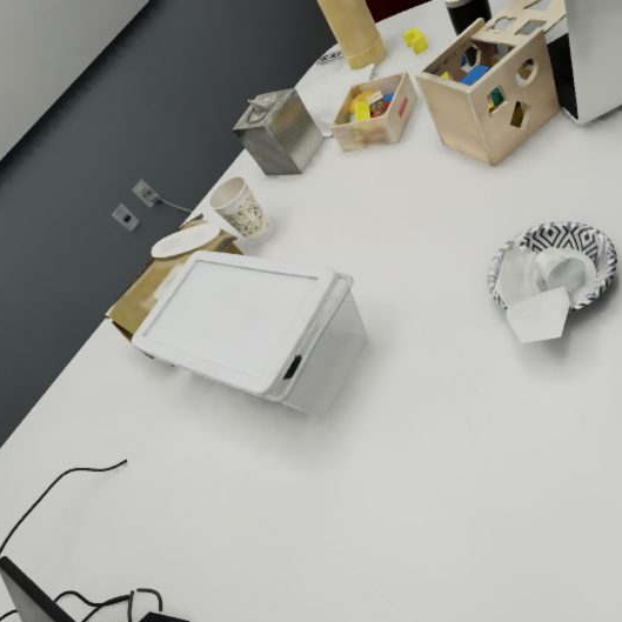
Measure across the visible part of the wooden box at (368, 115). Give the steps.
Physical size ≈ 17.5 cm
Opposite edges: (330, 125), (416, 103)
Size in pixels = √((416 - 330)² + (125 - 103)²) = 89 px
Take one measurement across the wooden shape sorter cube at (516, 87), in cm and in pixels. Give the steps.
Physical size ≈ 19.6 cm
Opposite edges: (466, 29), (546, 122)
Size in pixels = √((546 - 466)² + (122 - 29)²) = 123 px
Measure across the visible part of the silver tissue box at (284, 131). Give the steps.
Physical size ≈ 15.2 cm
Opposite edges: (251, 156), (309, 113)
Size in pixels = √((309 - 251)² + (156 - 113)²) = 72 px
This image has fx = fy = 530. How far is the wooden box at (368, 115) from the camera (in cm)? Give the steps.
Depth = focal length · physical size / size in pixels = 530 · 17.5 / 89 = 104.2 cm
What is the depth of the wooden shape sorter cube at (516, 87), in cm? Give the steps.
Depth = focal length · physical size / size in pixels = 530 · 19.6 / 123 = 84.5 cm
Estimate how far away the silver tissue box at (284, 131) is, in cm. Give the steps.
Depth = focal length · physical size / size in pixels = 530 · 15.2 / 72 = 111.9 cm
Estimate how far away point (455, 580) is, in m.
0.557
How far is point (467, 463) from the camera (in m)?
0.618
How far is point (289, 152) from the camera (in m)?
1.096
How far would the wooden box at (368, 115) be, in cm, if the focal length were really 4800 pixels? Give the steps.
Depth = focal length · physical size / size in pixels = 4800 · 17.5 / 89 = 943.8 cm
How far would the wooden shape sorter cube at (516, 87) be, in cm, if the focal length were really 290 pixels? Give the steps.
Depth = focal length · physical size / size in pixels = 290 · 19.6 / 123 = 46.2 cm
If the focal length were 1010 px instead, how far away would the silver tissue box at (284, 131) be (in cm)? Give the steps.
Depth = focal length · physical size / size in pixels = 1010 · 15.2 / 72 = 213.2 cm
